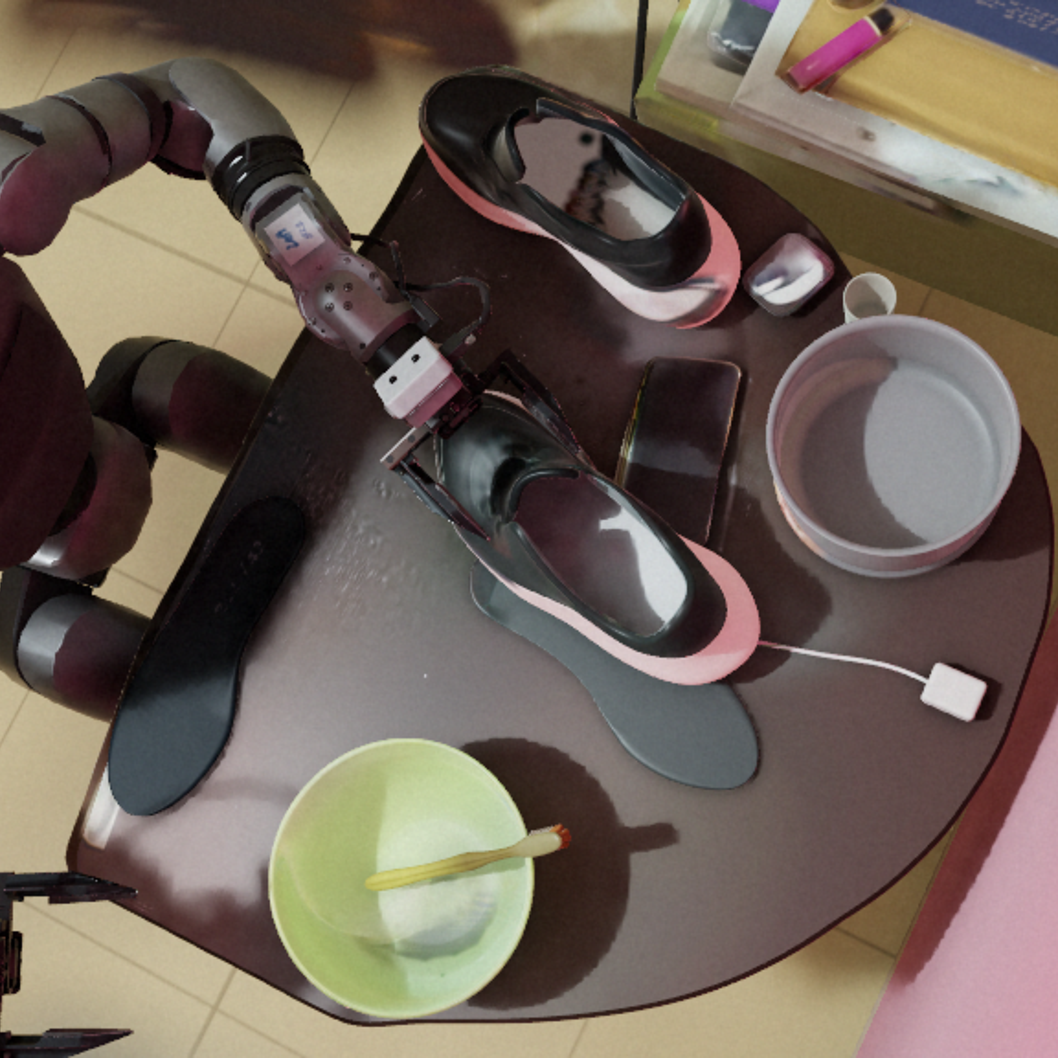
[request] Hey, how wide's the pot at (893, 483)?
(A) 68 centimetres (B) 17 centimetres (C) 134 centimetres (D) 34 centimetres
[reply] B
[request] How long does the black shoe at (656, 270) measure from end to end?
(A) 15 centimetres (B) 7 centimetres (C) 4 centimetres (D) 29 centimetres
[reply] D
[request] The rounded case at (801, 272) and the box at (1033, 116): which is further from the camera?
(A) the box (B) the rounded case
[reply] A
